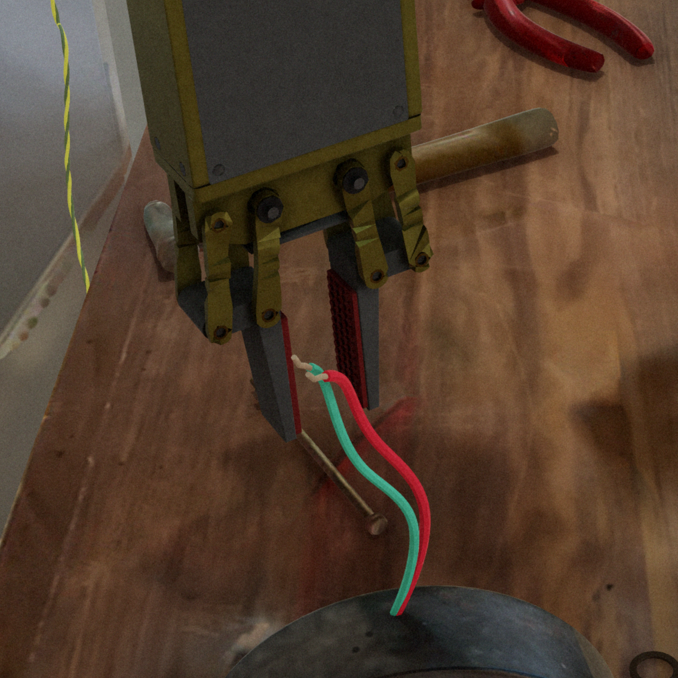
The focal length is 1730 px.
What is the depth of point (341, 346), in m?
0.69
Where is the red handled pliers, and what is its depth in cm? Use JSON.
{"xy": [500, 10], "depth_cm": 104.4}
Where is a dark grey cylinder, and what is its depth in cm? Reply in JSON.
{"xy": [410, 639], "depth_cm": 45.6}
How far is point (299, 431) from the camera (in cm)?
68.5
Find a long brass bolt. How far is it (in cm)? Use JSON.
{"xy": [377, 525], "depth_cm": 68.2}
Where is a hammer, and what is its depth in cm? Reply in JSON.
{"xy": [464, 149], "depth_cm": 90.3}
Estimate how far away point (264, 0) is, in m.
0.57
